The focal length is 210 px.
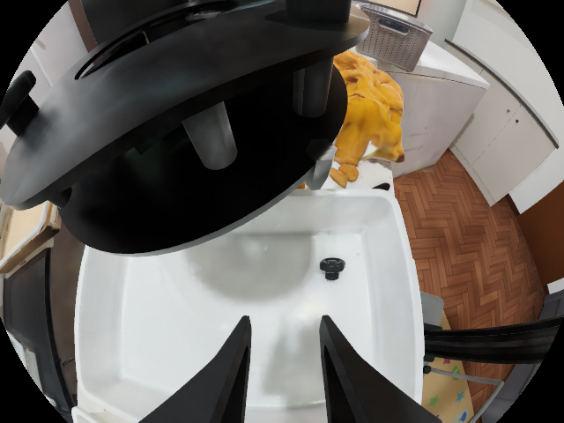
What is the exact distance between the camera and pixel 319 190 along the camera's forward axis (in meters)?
0.245

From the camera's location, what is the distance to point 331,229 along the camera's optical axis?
0.995 ft

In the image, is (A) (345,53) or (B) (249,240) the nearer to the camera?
(B) (249,240)

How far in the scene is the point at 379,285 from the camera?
9.79 inches

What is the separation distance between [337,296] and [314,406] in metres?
0.166

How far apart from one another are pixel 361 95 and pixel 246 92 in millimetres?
299

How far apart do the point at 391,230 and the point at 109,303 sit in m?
0.426

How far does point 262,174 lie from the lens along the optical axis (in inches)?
2.75

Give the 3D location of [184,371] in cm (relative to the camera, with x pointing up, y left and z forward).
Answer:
(-22.6, 13.8, 20.9)

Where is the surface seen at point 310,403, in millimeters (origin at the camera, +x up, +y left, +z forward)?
(-258, -39, 193)

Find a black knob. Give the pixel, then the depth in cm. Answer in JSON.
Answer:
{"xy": [335, 264], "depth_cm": 25.4}

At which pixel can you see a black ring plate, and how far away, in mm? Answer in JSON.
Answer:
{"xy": [241, 50], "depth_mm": 30}

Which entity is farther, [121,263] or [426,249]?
[426,249]

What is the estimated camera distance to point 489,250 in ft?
3.251

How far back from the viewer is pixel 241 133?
78 millimetres

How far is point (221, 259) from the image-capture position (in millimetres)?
289

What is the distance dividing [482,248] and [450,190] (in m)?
0.521

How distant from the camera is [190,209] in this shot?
0.211 ft

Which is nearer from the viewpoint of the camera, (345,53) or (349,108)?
(349,108)
